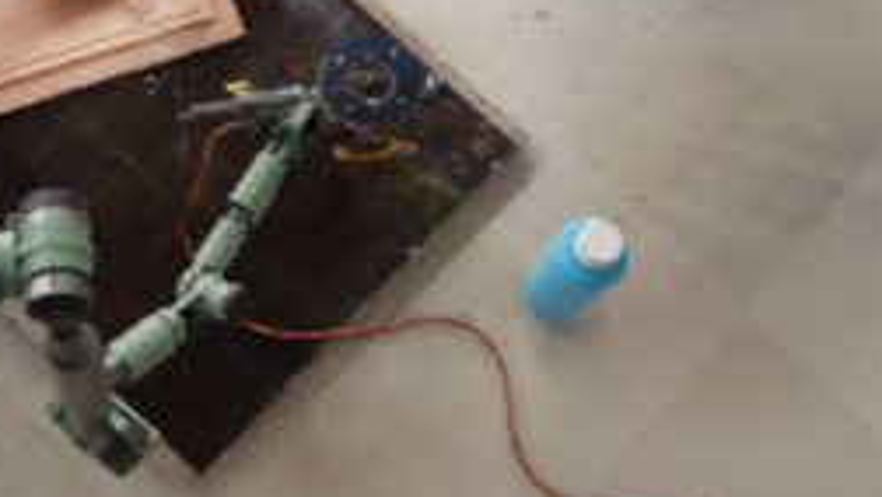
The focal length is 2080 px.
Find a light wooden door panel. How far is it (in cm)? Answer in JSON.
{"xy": [8, 47], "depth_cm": 342.8}
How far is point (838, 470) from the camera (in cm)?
328.4
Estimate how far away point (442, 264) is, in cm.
337.6
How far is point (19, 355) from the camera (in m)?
3.281
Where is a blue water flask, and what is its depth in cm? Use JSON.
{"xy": [565, 292], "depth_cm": 318.9}
